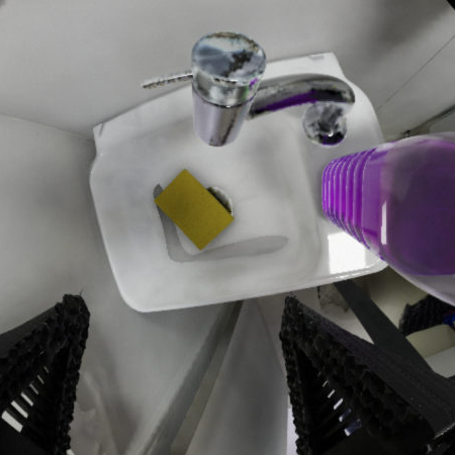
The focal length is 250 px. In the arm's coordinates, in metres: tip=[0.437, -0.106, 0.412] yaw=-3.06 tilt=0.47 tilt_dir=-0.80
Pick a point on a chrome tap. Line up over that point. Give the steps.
Chrome tap: at (240, 64)
Spot straight below the gripper: (249, 230)
Error right in the image ≈ 0.021 m (measured in the arm's xy plane; from this camera angle, the point appears left of the landing spot)
Error up in the image ≈ 0.098 m
Image right, in the arm's axes = (cos(yaw), sin(yaw)) = (cos(-3.06), sin(-3.06)) = (-0.997, -0.082)
Image up, in the arm's axes = (-sin(yaw), cos(yaw)) = (0.082, -0.997)
Move = error right × image right + error up × image up = 0.021 × (-0.997, -0.082) + 0.098 × (0.082, -0.997) = (-0.013, -0.099) m
Target = tip + move = (0.437, -0.106) + (-0.013, -0.099) = (0.424, -0.205) m
Distance to move = √((-0.013)² + (-0.099)²) = 0.100 m
Lined up before the move (within 0.02 m)? 0.100 ≥ 0.02, so no
